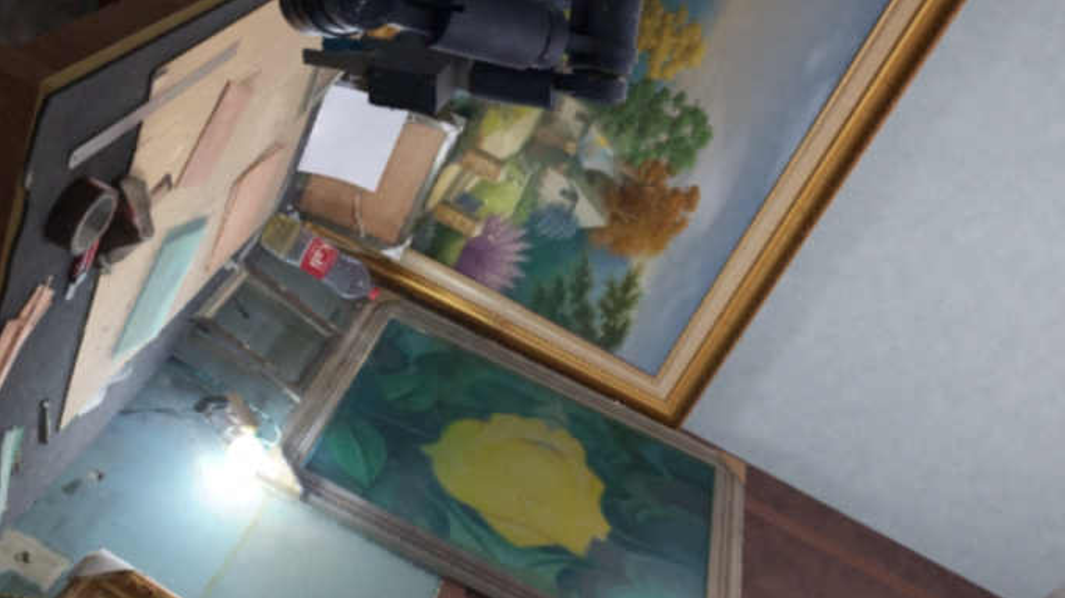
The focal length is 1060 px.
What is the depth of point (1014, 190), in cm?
231.0
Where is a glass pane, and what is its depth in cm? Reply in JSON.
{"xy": [157, 284], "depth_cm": 188.6}
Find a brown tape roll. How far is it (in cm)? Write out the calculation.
Position in the image: (83, 204)
Opposite edges: (62, 249), (100, 180)
Apparent span = √((100 - 62)² + (249 - 180)²) = 79 px
Real span ≈ 10.1 cm
Depth = focal length × real span / apparent span = 1060 × 10.1 / 79 = 135.5 cm
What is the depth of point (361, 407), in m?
2.394
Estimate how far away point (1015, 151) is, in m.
2.276
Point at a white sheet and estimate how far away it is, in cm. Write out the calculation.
Position in the image: (366, 148)
Opposite edges: (314, 124), (390, 153)
Apparent span = √((390 - 314)² + (153 - 124)²) = 81 px
Real span ≈ 19.8 cm
Depth = focal length × real span / apparent span = 1060 × 19.8 / 81 = 259.1 cm
